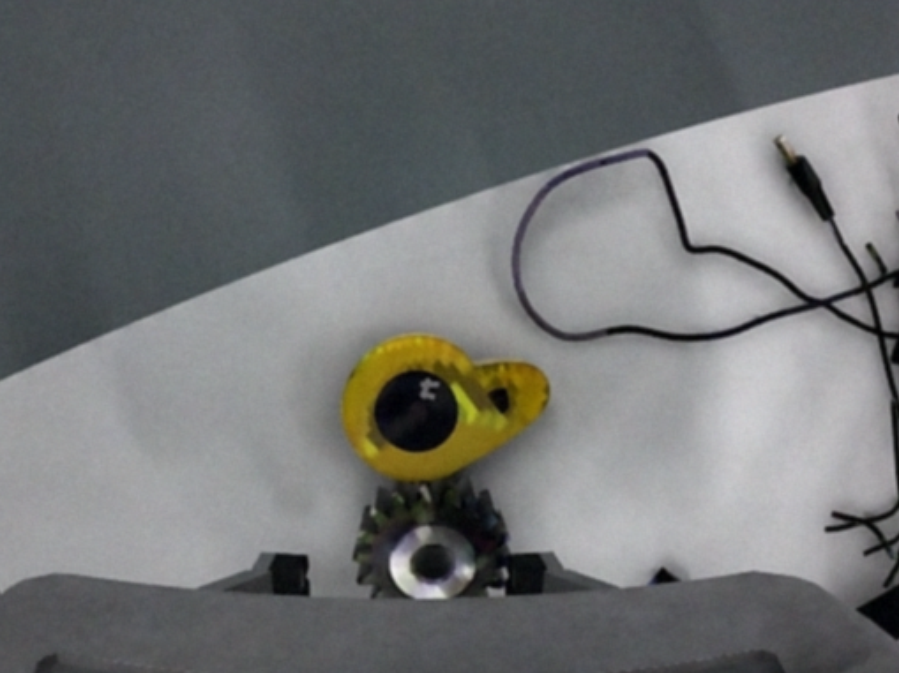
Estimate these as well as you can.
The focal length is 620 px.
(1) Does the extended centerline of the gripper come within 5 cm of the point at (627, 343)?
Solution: No.
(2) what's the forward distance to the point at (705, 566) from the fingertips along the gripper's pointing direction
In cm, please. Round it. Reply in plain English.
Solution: 2 cm in the pointing direction.
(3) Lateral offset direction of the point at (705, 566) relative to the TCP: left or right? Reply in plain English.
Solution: My answer: right.
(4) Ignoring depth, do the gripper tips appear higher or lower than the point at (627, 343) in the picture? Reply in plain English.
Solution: In the picture, the gripper tips appear lower than the point at (627, 343).
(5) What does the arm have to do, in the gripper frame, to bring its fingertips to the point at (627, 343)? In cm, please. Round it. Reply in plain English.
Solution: The gripper should go 8 cm to the right, 7 cm up and 2 cm forward.
